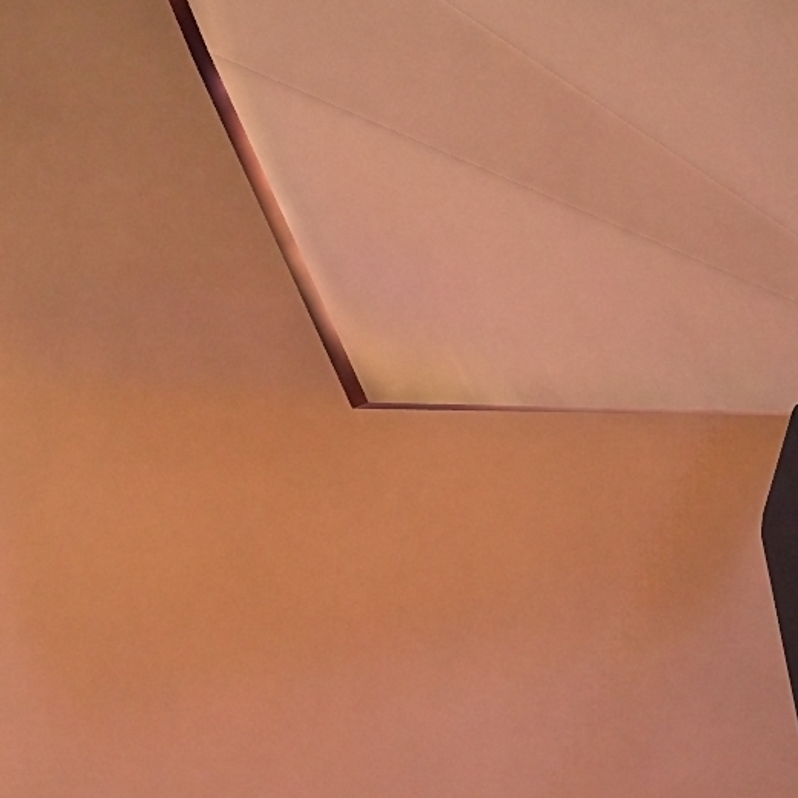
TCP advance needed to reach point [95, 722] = 9.9 cm
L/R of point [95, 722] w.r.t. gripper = Left
